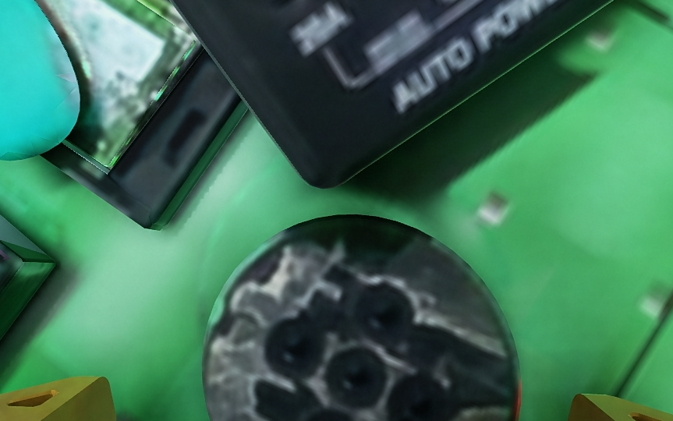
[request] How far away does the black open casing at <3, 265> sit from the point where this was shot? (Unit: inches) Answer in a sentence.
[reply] Seen from the camera, the black open casing at <3, 265> lies at a depth of 4.2 inches.
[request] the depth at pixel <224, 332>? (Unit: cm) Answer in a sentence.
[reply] The estimated depth of pixel <224, 332> from the camera is 11.4 centimetres.
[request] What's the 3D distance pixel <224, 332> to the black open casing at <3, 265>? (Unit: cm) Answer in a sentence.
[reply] The Euclidean distance from pixel <224, 332> to the black open casing at <3, 265> measures 4.9 centimetres.
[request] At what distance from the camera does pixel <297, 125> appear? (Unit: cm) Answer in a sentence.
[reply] In camera coordinates, pixel <297, 125> has a depth of 8.7 centimetres.
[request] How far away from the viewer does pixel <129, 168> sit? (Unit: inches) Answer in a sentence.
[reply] Measured from the camera, pixel <129, 168> is 4.4 inches away.
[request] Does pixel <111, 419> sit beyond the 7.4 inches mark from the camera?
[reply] Nope
